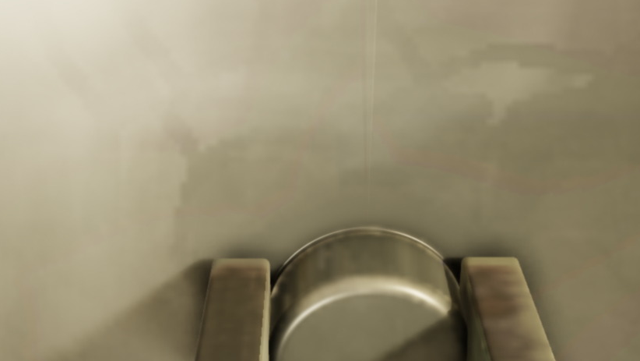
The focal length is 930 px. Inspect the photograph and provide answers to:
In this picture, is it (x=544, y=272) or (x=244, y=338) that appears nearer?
(x=244, y=338)

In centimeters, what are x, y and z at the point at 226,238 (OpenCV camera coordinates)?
(-1.2, 0.7, 12.0)

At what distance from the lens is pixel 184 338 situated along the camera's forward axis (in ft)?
0.42

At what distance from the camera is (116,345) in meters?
0.13

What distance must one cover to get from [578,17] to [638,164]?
0.02m

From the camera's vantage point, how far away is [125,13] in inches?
4.20

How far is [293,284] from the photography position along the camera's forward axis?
0.12 meters

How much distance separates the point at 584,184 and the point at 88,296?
0.07 m

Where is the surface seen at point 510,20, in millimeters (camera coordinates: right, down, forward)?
(22, -18, 108)

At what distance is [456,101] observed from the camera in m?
0.11

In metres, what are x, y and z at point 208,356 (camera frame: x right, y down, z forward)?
(-0.012, 0.019, 0.099)

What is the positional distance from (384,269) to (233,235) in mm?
21

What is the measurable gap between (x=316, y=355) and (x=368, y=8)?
0.137 ft

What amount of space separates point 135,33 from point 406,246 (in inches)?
1.66

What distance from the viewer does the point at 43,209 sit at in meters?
0.12

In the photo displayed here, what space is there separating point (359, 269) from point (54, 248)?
40 mm

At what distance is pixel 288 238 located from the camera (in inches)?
4.73

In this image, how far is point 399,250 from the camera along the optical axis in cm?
11.6

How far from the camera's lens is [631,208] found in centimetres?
11.9
